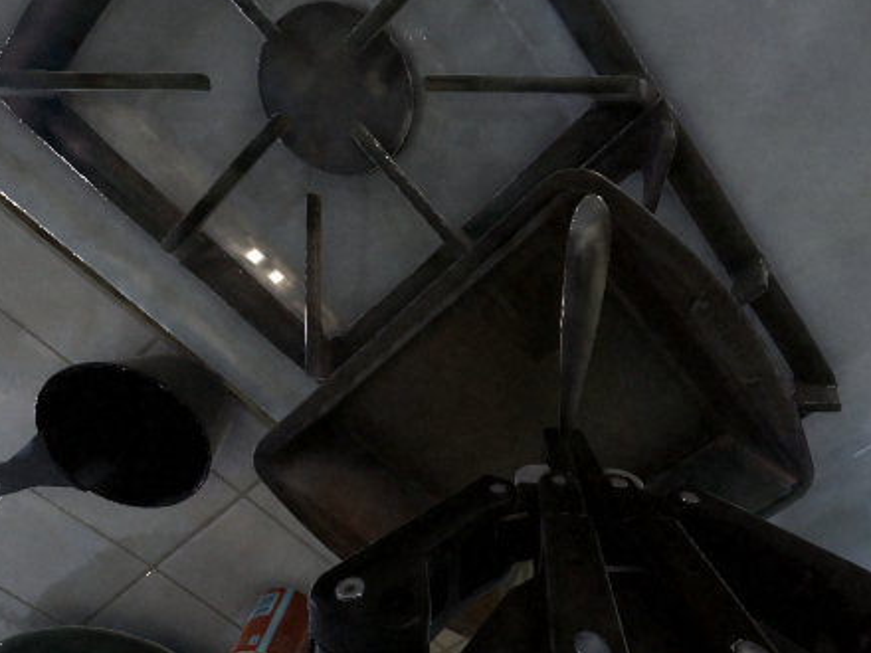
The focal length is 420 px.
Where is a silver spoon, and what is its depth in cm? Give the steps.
Pixel: (586, 246)
Endpoints: (569, 435), (593, 194)
Span in pixels = sqrt((593 - 569)**2 + (435 - 194)**2) = 242 px
Real span ~ 8.7 cm
Depth = focal length * real span / span in pixels = 420 * 8.7 / 242 = 15.1 cm
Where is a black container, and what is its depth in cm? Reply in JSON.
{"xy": [103, 406], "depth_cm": 26.4}
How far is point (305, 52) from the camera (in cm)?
21.9
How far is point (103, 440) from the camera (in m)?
0.263
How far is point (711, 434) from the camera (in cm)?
26.4
